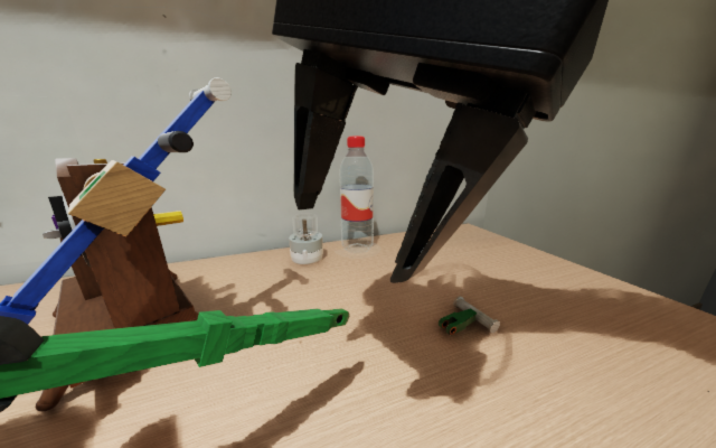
the yellow knobbed rod at pixel x=161, y=216 camera range (m) = 0.240
the light wooden block at pixel x=101, y=206 camera range (m) = 0.143
the surface at x=448, y=83 camera range (m) = 0.062
the water bottle at pixel x=359, y=204 camera range (m) = 0.418
the small domed lamp at pixel x=305, y=250 camera range (m) = 0.397
the green forked block at pixel x=467, y=317 camera range (m) = 0.262
the surface at x=299, y=199 depth (from camera) (m) = 0.132
the surface at x=687, y=244 z distance from camera (m) = 1.105
